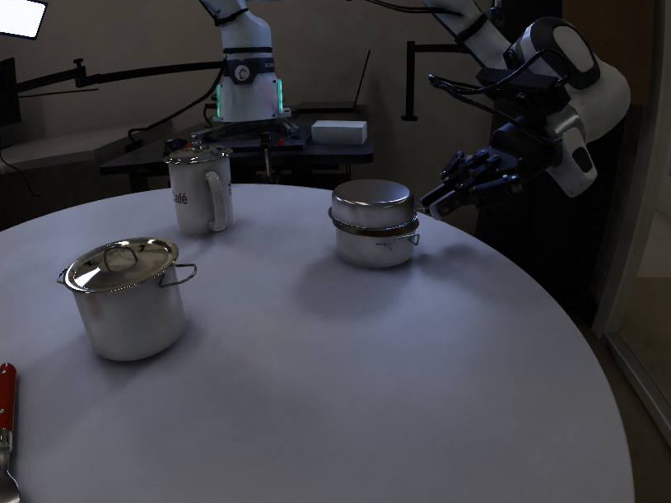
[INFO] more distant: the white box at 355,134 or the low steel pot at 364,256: The white box
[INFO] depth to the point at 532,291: 39 cm
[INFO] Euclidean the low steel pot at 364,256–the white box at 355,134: 48 cm
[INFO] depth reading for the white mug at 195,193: 51 cm
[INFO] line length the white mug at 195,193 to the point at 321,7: 154 cm
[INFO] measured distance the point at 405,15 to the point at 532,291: 168 cm
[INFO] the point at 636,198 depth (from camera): 123 cm
